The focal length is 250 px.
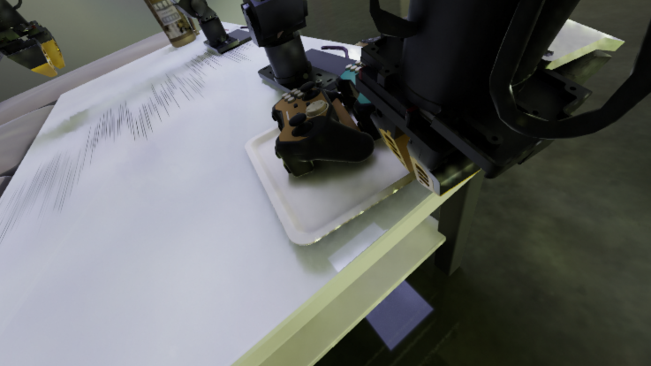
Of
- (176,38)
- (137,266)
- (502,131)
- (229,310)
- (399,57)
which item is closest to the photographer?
(502,131)

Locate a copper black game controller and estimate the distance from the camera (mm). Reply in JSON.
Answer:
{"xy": [297, 147], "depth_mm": 229}

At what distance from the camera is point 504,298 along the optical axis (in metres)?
0.557

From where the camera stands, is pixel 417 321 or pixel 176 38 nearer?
pixel 417 321

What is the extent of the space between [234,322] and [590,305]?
0.699 meters

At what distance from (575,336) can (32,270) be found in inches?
34.22

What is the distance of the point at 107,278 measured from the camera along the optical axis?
0.827 feet

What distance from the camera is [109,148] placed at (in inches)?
18.83

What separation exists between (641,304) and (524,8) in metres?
0.756

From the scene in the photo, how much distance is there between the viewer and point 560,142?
791 mm

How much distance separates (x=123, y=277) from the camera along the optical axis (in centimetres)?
24.8

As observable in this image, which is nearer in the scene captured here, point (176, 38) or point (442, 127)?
point (442, 127)

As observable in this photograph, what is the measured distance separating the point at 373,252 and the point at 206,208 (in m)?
0.193

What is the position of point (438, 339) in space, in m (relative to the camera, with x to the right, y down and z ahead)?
(0.241, 0.332, 0.539)

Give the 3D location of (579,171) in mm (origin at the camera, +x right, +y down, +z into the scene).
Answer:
(713, -31, 710)

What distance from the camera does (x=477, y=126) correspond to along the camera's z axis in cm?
10.4

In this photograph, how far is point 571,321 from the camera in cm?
50.3

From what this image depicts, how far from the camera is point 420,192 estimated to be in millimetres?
224
